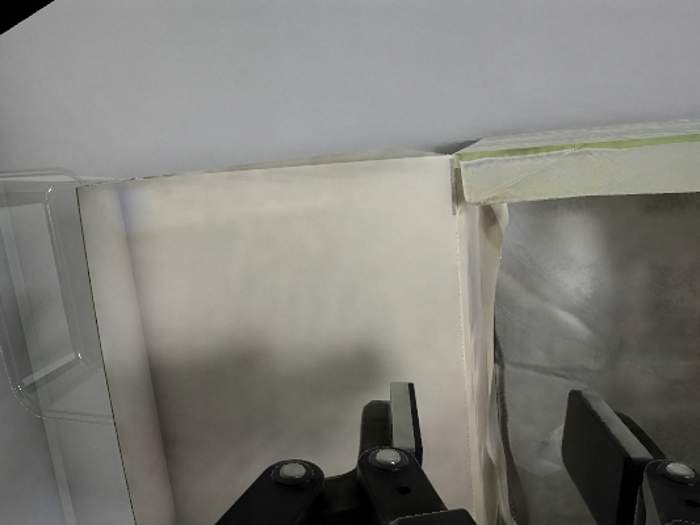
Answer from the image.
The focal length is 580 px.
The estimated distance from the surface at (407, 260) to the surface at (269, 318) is six centimetres.
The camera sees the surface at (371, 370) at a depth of twenty-four centimetres.
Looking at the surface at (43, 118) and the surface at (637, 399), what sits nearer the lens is the surface at (637, 399).
